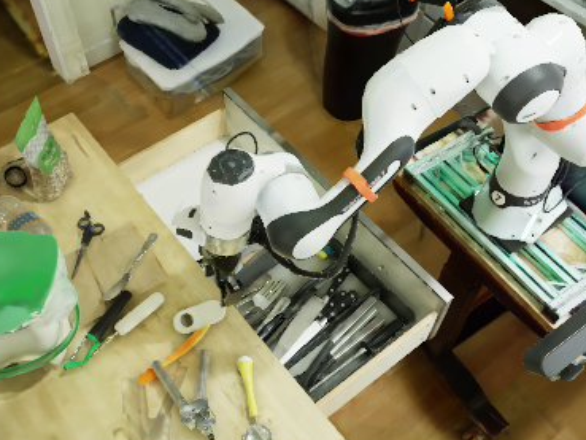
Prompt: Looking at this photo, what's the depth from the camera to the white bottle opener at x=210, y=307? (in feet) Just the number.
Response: 4

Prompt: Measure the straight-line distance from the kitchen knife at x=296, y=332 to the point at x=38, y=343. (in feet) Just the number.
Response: 2

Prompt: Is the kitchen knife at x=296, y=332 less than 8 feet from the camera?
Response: Yes.

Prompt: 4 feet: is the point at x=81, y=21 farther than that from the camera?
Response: Yes.

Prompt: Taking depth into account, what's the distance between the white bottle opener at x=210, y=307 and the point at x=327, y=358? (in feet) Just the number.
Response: 1

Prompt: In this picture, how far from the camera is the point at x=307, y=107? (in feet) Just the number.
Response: 9

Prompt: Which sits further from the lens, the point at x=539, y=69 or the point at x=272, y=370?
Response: point at x=272, y=370

